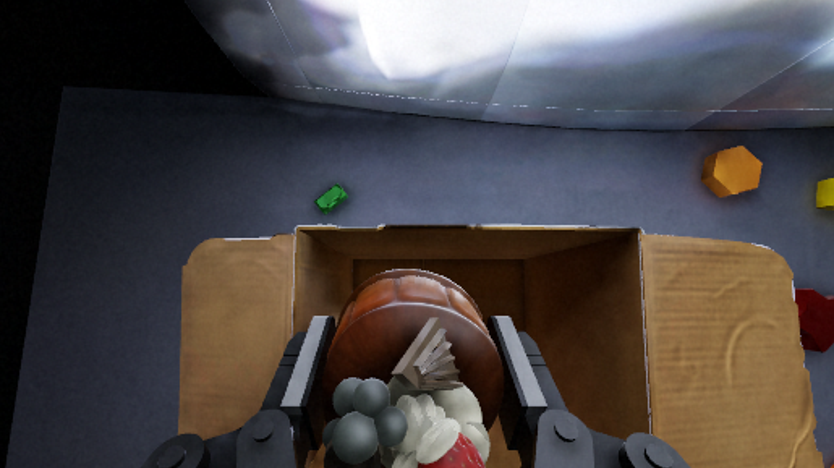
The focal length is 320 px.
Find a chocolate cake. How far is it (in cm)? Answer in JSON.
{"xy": [392, 384], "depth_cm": 8.3}
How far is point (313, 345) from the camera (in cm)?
10.0
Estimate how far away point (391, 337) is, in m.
0.087
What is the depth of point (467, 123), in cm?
34.5
